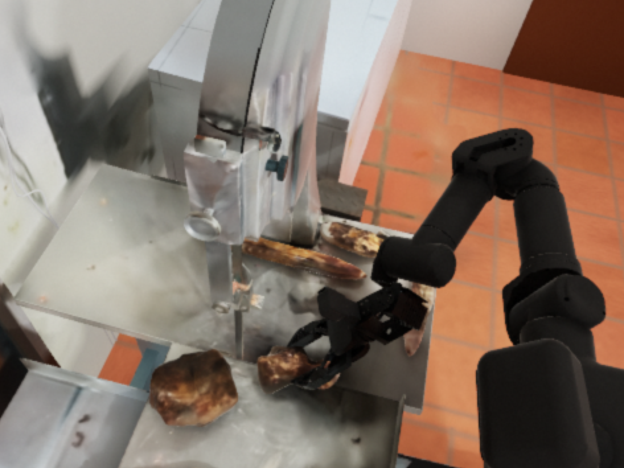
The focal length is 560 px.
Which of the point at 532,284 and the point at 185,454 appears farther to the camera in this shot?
the point at 185,454

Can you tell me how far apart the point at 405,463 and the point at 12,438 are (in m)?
0.767

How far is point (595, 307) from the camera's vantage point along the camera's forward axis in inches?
31.80

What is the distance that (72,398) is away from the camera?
3.751 feet

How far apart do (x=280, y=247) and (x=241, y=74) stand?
27.04 inches

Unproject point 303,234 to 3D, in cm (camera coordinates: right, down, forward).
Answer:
(-2.0, 0.1, 125.2)

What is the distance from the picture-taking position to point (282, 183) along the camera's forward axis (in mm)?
754

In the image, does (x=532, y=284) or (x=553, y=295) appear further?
(x=532, y=284)

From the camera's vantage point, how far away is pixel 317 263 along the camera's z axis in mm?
1226

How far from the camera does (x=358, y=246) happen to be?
4.139ft

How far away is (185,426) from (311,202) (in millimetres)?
511

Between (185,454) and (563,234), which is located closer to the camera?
(563,234)

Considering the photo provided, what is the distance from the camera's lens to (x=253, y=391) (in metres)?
1.074

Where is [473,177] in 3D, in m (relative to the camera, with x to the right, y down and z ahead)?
(0.292, -0.102, 1.006)

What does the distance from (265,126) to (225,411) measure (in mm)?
609

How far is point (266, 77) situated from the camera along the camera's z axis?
0.583 m

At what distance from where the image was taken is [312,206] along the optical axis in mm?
1220
